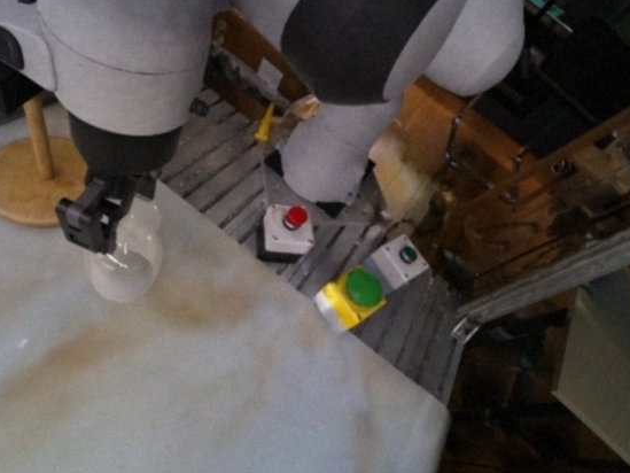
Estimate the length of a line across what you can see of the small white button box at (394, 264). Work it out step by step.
Actual size ≈ 6.8 cm
Endpoints: (381, 246), (406, 281)
Size in the image = √((406 − 381)² + (281 − 246)²) = 43 px
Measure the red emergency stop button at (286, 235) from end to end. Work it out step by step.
Actual size ≈ 9.6 cm
Endpoints: (286, 205), (286, 263)
Size in the image = 263 − 205 = 58 px
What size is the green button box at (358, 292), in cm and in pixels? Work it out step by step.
Actual size ≈ 10.3 cm
Endpoints: (324, 315), (378, 280)
Size in the image = √((378 − 324)² + (315 − 280)²) = 64 px
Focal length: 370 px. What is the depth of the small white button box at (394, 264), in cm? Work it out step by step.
Distance = focal length × actual size ÷ size in the image = 370 × 6.8 ÷ 43 = 58.5 cm
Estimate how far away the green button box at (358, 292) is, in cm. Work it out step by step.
Distance = focal length × actual size ÷ size in the image = 370 × 10.3 ÷ 64 = 59.5 cm
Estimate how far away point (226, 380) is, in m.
0.48
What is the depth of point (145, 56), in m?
0.18
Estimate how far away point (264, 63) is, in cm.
108.1
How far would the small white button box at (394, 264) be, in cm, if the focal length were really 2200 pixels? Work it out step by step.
Distance = focal length × actual size ÷ size in the image = 2200 × 6.8 ÷ 43 = 347.9 cm
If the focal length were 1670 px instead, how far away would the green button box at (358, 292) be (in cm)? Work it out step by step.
Distance = focal length × actual size ÷ size in the image = 1670 × 10.3 ÷ 64 = 268.8 cm
